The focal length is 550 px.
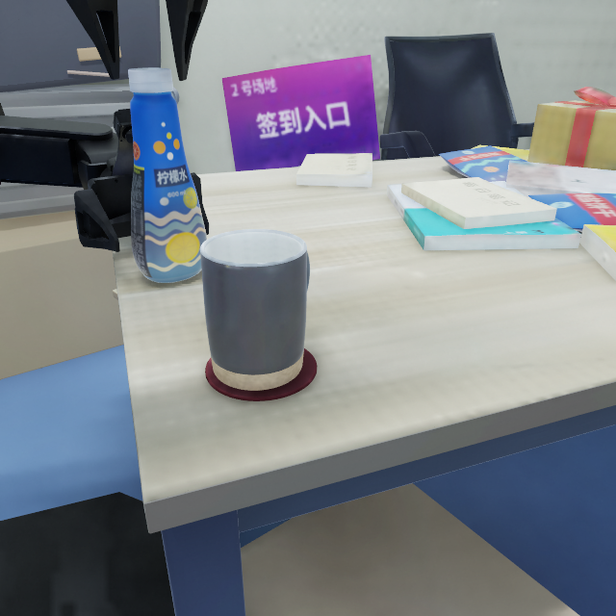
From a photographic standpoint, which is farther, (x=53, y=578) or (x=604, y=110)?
(x=604, y=110)

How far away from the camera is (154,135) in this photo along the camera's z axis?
0.534 meters

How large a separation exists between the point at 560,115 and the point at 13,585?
48.29 inches

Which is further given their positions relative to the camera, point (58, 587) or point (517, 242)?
point (58, 587)

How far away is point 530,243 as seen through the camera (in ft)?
2.288

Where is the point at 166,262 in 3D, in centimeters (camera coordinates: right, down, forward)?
(-14.9, -4.8, 58.0)

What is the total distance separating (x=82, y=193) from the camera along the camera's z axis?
59.3cm

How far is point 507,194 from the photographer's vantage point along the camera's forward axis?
2.636 ft

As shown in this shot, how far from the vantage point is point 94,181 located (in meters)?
0.624

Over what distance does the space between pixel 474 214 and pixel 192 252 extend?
1.215 ft

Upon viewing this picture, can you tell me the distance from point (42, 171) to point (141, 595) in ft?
1.997

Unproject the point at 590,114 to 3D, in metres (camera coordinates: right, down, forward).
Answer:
(0.517, -0.355, 1.004)

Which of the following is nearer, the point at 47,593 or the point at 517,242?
the point at 517,242

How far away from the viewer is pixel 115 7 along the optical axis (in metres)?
0.532

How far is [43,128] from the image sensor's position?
2.330ft

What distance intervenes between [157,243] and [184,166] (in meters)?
0.085

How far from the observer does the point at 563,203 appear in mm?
794
